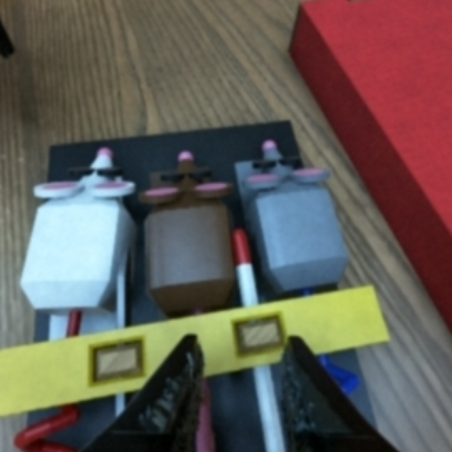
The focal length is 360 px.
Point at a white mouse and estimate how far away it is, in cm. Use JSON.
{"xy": [93, 230], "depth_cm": 15.3}
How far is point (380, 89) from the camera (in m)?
0.20
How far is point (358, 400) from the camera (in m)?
0.16
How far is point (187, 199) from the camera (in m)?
0.17
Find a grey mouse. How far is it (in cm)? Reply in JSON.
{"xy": [314, 239], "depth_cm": 15.7}
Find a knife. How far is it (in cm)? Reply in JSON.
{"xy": [122, 321], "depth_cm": 13.6}
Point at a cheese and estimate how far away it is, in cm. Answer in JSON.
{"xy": [71, 380], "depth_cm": 12.1}
